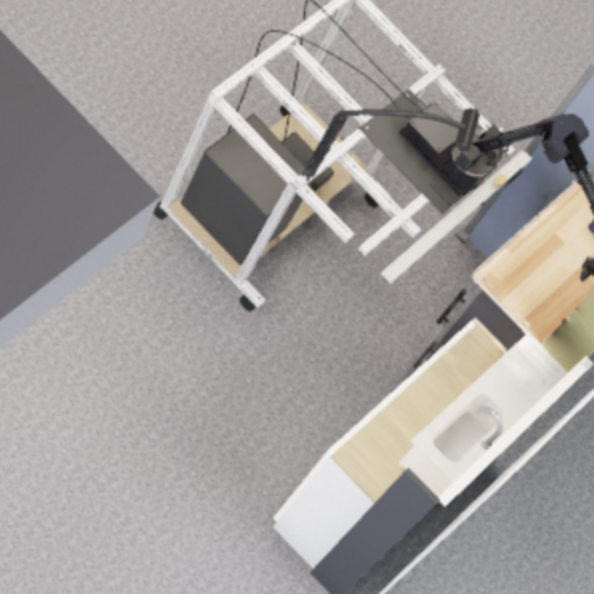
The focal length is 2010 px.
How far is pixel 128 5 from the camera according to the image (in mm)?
4976

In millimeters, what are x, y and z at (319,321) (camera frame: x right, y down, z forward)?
(53, 57, 4761)

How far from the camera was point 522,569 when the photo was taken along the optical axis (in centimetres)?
463.5

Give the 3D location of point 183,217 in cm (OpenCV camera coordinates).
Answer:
(-26.1, -18.3, 467.8)

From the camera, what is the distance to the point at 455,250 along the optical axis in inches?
194.38

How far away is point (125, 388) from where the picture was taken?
456.3cm

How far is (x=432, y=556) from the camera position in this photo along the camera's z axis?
15.058ft

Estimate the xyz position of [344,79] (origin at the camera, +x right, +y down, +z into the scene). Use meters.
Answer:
(0.120, -0.542, 5.055)

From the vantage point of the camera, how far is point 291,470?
458.6 cm

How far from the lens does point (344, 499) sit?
417.2cm

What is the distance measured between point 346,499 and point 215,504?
44.4 centimetres

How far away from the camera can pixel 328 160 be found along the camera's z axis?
4.246m

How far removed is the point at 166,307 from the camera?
4.671 m
